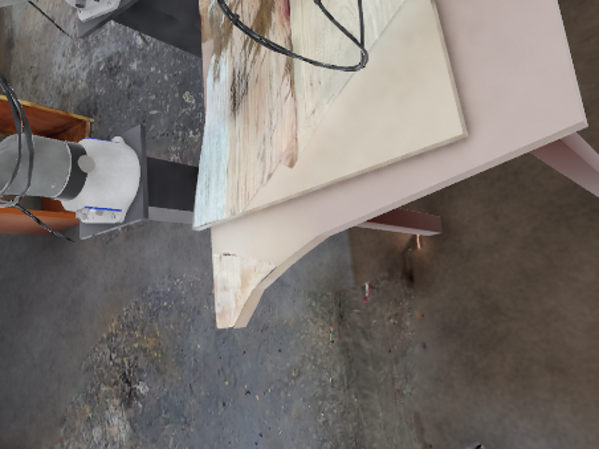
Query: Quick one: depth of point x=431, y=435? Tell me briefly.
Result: The picture puts point x=431, y=435 at a depth of 154 cm.
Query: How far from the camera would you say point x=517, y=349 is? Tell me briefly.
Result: The depth of point x=517, y=349 is 141 cm.
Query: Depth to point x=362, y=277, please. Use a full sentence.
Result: From where the picture was taken, point x=362, y=277 is about 172 cm away.
